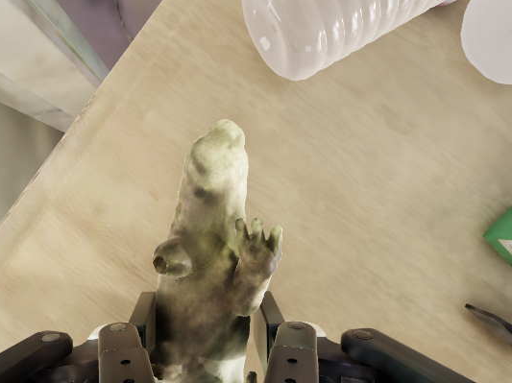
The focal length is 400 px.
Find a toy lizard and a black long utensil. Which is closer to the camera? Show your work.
Toy lizard: at (204, 275), depth ≈ 14.2 cm
Black long utensil: at (499, 323), depth ≈ 20.3 cm
Depths: 14.2 < 20.3
Closer: toy lizard
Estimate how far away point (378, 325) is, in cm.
22.5
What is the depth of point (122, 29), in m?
1.120
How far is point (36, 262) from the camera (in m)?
0.222
